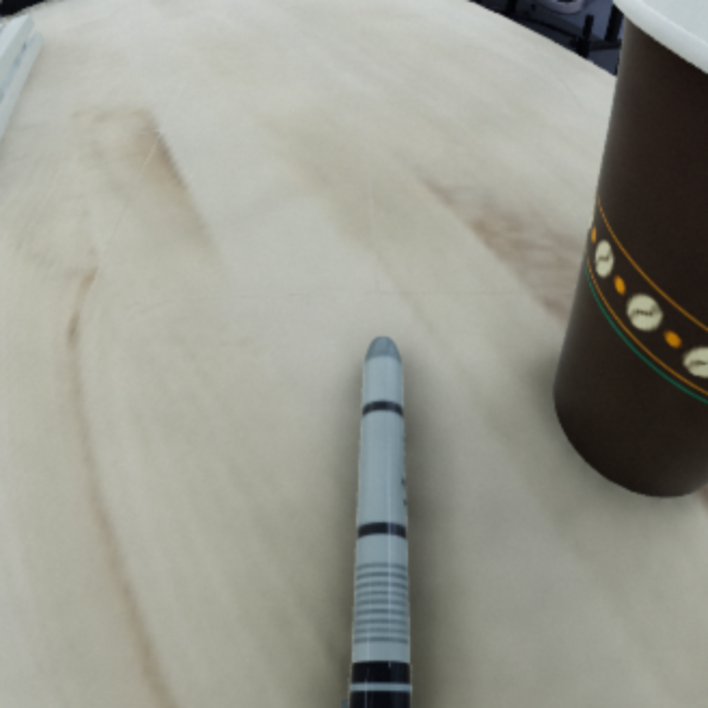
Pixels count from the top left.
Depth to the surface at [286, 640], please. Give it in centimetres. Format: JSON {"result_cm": 11}
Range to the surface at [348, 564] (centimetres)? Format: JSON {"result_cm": 12}
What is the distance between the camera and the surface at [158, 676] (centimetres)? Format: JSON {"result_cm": 10}
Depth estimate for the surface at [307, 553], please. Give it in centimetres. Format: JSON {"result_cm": 12}
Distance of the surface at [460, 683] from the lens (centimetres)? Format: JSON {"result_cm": 10}
